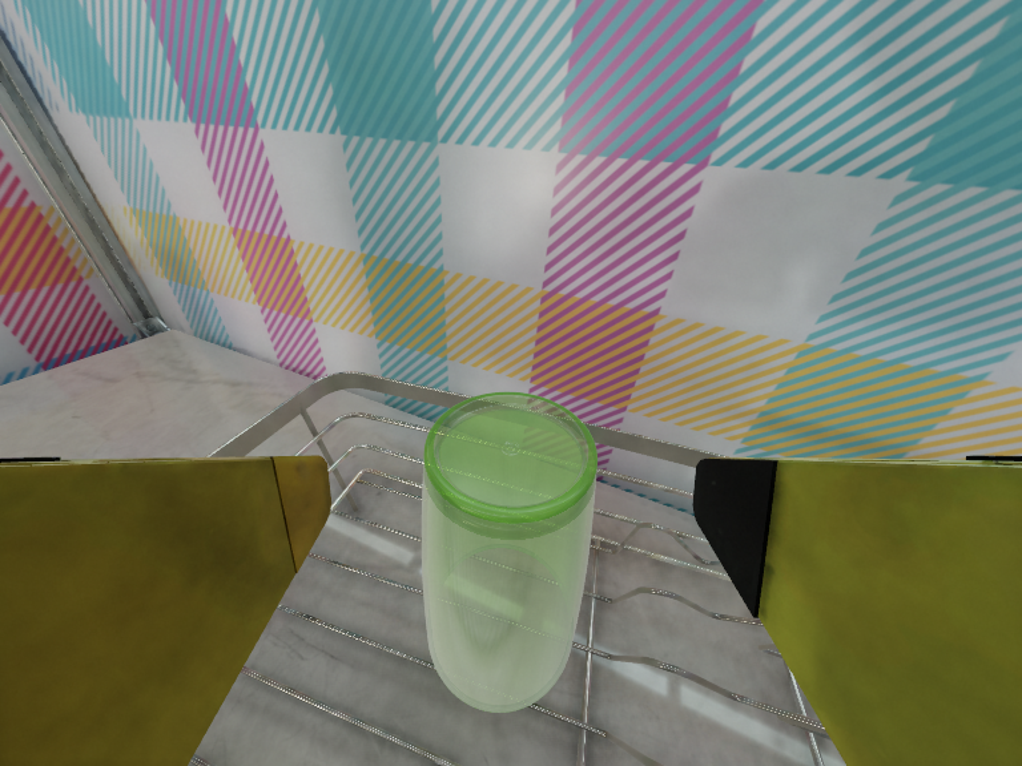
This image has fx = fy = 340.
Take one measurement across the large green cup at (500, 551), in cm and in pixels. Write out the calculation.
Real size ≈ 6.0 cm
Edge pixels: (421, 549), (588, 555)
Apparent size = √((588 - 421)² + (555 - 549)²) = 167 px
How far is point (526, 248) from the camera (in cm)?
24.9
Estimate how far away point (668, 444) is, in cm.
20.2
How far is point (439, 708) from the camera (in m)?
0.18
